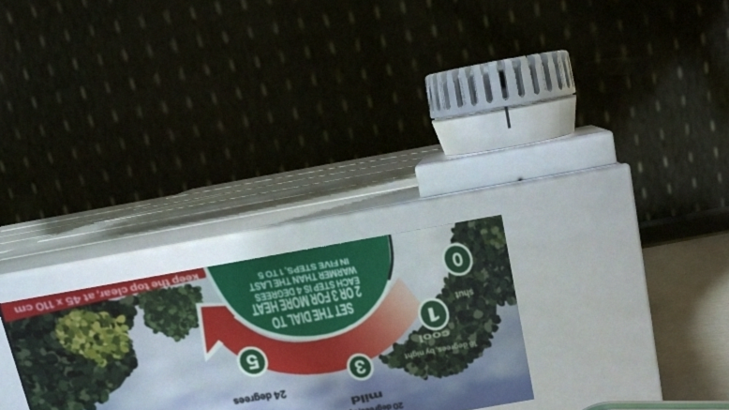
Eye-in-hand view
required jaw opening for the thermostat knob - 1.7 centimetres
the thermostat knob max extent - 5.8 centimetres
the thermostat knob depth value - 37.5 centimetres
